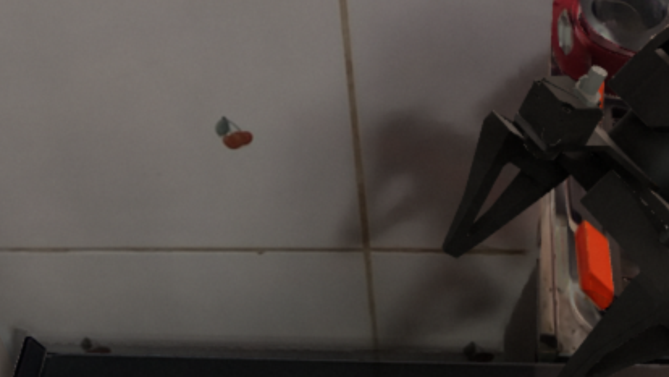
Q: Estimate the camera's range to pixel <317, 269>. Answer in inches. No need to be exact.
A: 43 in
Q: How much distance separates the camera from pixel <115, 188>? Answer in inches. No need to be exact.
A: 40 in
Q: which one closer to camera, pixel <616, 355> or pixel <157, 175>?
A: pixel <616, 355>
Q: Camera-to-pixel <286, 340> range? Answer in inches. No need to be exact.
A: 45 in
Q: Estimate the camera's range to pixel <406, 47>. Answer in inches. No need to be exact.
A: 36 in
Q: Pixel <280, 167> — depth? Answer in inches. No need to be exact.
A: 39 in
